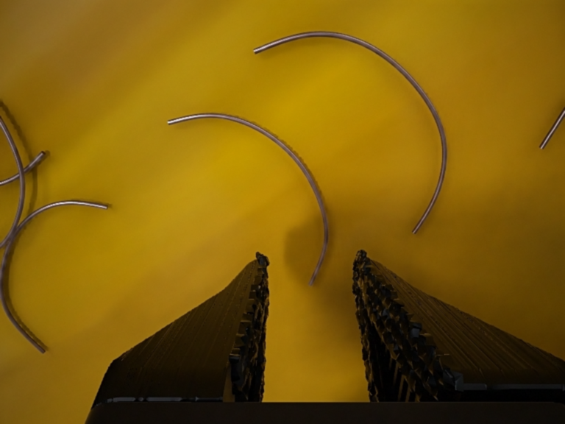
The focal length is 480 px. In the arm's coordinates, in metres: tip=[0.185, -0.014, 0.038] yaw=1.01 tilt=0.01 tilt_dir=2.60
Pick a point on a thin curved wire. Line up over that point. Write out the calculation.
Thin curved wire: at (34, 344)
Where the gripper would land: (308, 240)
Gap right in the image: about -0.106 m
Gap up in the image: about -0.047 m
Image right, in the arm's axes = (cos(yaw), sin(yaw)) = (cos(1.01), sin(1.01)) = (0.532, 0.847)
Image up, in the arm's axes = (-sin(yaw), cos(yaw)) = (-0.847, 0.532)
Move = gap right * image right + gap up * image up = -0.106 * (0.532, 0.847) + (-0.047) * (-0.847, 0.532) = (-0.017, -0.115) m
Target = tip + move = (0.185, -0.014) + (-0.017, -0.115) = (0.168, -0.129) m
Distance to move = sqrt((-0.017)^2 + (-0.115)^2) = 0.116 m
Lined up to begin with (within 0.02 m)? 0.116 >= 0.02, so no
